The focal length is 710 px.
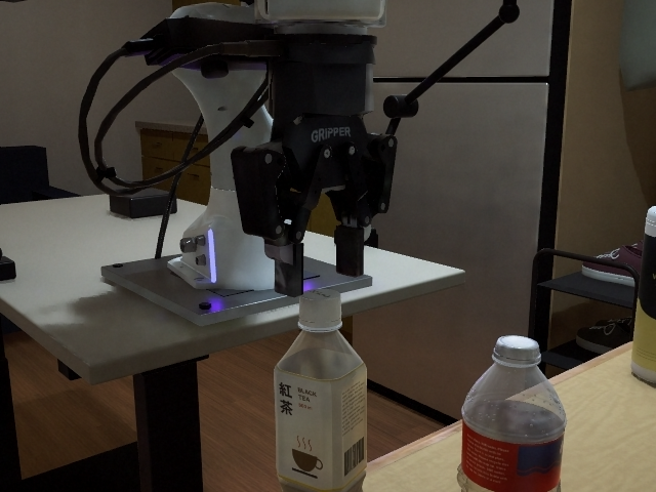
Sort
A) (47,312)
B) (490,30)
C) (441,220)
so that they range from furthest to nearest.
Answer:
(441,220), (490,30), (47,312)

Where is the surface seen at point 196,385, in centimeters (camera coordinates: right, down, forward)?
(-18.1, 19.3, 98.2)

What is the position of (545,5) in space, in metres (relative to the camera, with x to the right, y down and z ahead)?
(0.572, -0.631, 1.872)

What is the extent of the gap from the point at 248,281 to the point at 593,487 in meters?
0.53

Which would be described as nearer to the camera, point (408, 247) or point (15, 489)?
point (15, 489)

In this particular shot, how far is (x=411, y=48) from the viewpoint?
2.25 metres

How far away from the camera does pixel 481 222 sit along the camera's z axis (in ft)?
6.99

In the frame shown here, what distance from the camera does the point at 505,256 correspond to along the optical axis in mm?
2079

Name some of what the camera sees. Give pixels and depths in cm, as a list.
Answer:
- shoe rack [577, 282]: 198.8 cm
- clear plastic bottle [519, 451]: 44.6 cm

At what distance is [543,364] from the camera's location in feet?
7.08

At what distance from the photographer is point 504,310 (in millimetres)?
2108

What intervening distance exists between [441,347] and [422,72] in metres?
0.88

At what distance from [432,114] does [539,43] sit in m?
0.42

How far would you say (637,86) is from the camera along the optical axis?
6.678 ft

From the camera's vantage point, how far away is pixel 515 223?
80.28 inches

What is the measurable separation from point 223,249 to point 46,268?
37.9 centimetres

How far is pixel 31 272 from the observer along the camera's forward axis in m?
1.17

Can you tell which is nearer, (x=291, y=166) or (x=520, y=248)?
(x=291, y=166)
